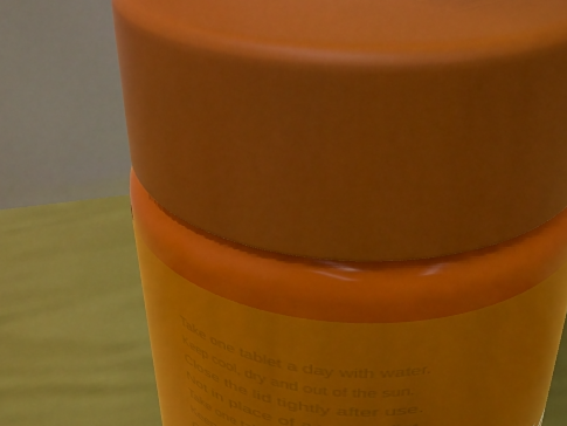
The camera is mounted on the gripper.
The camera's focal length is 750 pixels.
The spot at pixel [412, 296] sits 6.4 cm from the camera.
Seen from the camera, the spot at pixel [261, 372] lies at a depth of 7.2 cm.
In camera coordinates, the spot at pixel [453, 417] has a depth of 7.3 cm.
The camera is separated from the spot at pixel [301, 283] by 6.5 cm.
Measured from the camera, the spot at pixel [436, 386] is 7.0 cm away.
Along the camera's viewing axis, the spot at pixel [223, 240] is 6.8 cm out.
